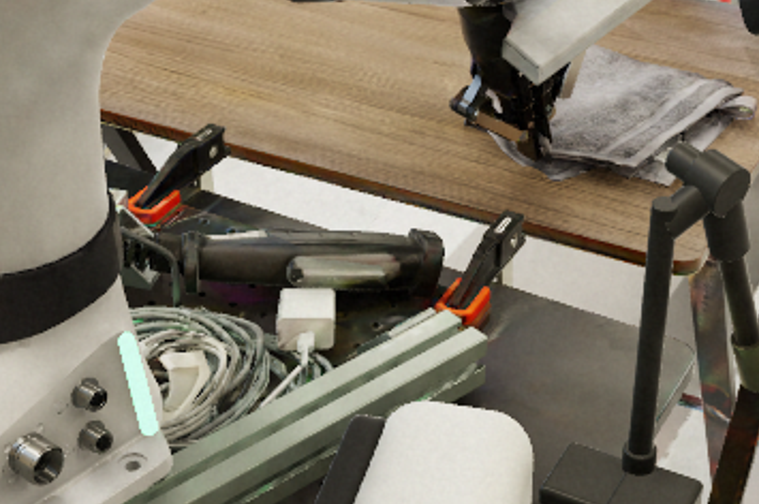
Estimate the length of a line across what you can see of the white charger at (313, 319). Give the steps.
Physical size ~ 3.7 cm
Edge pixels: (278, 319), (335, 319)
Apparent size = 335 - 278 = 57 px
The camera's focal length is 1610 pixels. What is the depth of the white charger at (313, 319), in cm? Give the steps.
Depth = focal length * physical size / apparent size = 1610 * 3.7 / 57 = 104.5 cm
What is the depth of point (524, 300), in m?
1.160
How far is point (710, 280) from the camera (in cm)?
130.5
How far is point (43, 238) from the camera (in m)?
0.807
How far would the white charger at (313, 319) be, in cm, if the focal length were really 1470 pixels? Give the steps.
Depth = focal length * physical size / apparent size = 1470 * 3.7 / 57 = 95.4 cm
